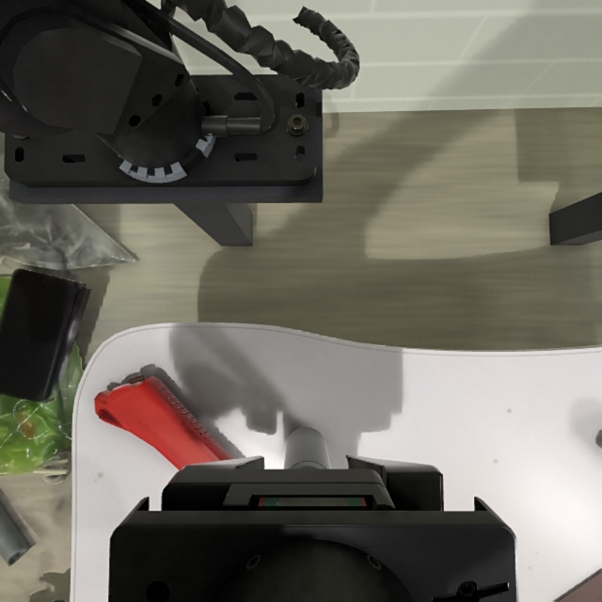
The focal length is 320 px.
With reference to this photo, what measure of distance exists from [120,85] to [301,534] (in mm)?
153

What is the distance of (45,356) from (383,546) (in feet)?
1.500

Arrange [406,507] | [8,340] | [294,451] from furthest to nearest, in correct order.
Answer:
[8,340] > [294,451] > [406,507]

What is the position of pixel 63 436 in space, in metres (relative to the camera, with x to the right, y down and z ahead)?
(-0.307, 0.176, 0.419)

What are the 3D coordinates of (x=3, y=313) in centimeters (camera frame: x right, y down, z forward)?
(-36.5, 1.6, 39.8)

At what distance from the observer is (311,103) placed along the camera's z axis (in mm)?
209

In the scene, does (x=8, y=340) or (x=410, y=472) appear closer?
(x=410, y=472)

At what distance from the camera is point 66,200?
0.222 meters

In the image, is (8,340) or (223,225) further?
(8,340)

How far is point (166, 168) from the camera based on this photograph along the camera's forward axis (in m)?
0.198

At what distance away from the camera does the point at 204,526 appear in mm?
80

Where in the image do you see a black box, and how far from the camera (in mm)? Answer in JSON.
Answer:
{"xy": [36, 357], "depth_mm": 395}

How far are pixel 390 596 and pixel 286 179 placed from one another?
19.9cm

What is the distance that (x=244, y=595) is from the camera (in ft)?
0.224

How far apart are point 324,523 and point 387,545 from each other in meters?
0.016

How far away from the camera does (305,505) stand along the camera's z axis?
0.087 metres

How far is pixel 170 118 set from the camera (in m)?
0.166

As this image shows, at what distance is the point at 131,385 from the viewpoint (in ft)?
0.652

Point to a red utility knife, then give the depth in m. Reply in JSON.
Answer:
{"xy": [159, 406], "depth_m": 0.195}
